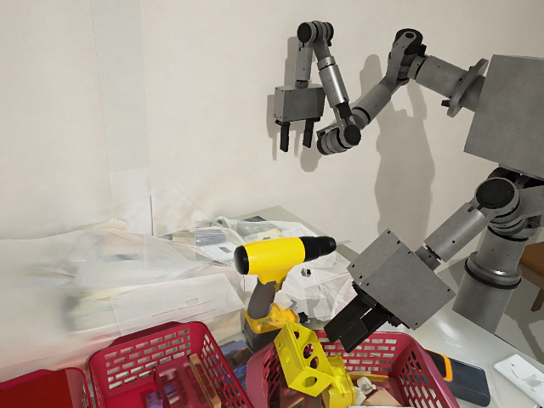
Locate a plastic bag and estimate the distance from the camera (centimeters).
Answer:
[134,246], 85.3 centimeters

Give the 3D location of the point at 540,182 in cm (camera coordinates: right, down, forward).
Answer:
(66.2, -5.3, 96.0)

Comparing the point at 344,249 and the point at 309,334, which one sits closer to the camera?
the point at 309,334

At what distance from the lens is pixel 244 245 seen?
0.640 m

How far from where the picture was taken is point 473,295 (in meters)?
1.105

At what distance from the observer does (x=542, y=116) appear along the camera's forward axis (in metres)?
0.869

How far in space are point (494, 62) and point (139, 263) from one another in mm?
940

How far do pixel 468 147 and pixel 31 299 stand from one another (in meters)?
1.038

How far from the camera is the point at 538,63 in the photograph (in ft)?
2.815

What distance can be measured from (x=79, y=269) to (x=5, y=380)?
0.859 feet

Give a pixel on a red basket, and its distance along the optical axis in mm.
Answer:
(122, 394), 606 mm

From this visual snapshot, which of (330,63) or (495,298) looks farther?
(495,298)

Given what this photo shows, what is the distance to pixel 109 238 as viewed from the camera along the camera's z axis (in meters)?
0.855

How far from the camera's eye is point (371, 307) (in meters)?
0.547

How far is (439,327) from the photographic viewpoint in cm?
80.6

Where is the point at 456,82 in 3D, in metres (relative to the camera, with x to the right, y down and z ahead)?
(0.495, -0.326, 1.042)

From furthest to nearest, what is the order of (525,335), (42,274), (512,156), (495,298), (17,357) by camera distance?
(525,335) → (495,298) → (512,156) → (42,274) → (17,357)

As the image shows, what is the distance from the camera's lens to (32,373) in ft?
1.739

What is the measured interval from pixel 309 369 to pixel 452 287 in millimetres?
1969

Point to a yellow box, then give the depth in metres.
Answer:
(305, 376), 0.533 metres
